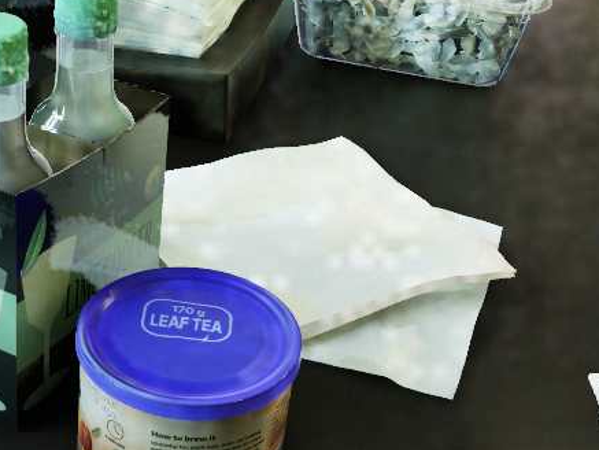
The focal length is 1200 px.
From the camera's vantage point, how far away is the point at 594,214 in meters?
0.708

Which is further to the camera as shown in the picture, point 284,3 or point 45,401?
point 284,3

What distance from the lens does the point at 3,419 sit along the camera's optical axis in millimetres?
496

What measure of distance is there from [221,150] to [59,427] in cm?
25.9

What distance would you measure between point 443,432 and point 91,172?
19.2 cm

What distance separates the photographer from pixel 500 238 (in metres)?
0.673

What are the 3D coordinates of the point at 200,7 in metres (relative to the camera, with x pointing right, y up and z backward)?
(-0.059, 0.130, -0.713)

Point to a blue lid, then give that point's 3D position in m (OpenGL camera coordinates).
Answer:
(232, 328), at (-0.026, -0.041, -0.470)

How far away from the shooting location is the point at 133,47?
73.8cm

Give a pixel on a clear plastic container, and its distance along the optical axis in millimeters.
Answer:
[483,28], 804 millimeters

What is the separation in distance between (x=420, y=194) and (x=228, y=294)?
24.0cm

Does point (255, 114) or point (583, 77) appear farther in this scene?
point (583, 77)

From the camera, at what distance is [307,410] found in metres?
0.530

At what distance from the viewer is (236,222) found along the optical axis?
63.1 cm

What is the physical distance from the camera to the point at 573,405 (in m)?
0.557

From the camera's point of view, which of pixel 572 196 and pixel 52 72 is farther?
pixel 572 196

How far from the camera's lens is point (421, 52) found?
0.826 m

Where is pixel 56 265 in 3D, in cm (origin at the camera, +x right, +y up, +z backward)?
(-9.7, -1.6, -47.8)

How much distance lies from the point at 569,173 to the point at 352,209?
0.168 metres
